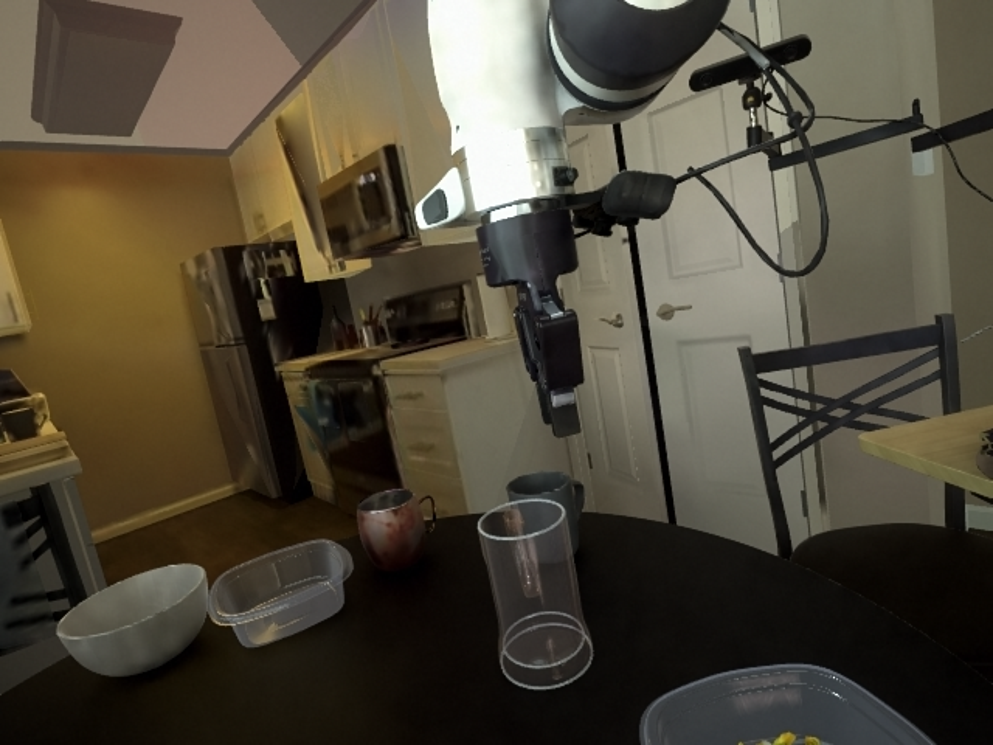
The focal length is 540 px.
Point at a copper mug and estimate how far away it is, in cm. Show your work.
Location: (394, 525)
Opposite edges: (396, 489), (396, 570)
Apparent size = 570 - 489 = 81 px
Physical size ~ 12.3 cm
Depth = focal length * physical size / apparent size = 540 * 12.3 / 81 = 82.0 cm
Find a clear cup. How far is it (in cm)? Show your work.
Location: (553, 607)
Opposite edges: (495, 602), (578, 585)
Apparent size = sqrt((578 - 495)**2 + (602 - 585)**2) = 85 px
Physical size ~ 8.2 cm
Depth = focal length * physical size / apparent size = 540 * 8.2 / 85 = 52.1 cm
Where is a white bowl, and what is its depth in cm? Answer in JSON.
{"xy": [149, 602], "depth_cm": 74.8}
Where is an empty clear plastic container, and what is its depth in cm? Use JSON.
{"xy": [304, 578], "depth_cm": 80.5}
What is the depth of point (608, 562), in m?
0.710
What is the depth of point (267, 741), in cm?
51.1
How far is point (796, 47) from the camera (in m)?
0.814
